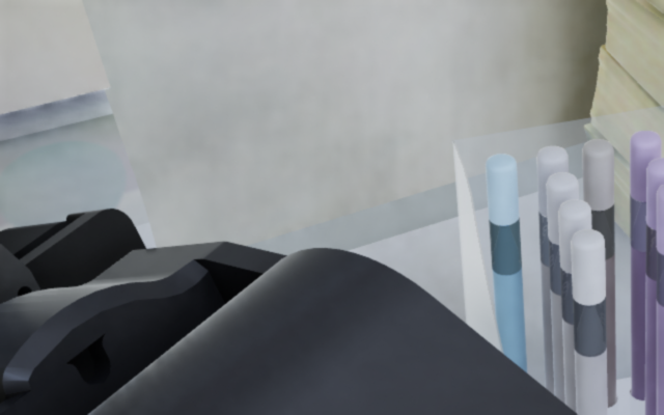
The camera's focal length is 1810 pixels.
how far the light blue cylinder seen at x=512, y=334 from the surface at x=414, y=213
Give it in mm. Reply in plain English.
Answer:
Straight line: 202mm.
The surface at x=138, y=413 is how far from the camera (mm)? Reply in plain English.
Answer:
Depth: 261mm.
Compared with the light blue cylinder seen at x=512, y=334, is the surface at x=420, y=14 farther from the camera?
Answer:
yes
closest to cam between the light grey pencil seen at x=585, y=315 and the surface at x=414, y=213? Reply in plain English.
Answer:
The light grey pencil seen at x=585, y=315 is closer.
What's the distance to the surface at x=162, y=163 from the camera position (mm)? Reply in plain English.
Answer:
About 692mm.
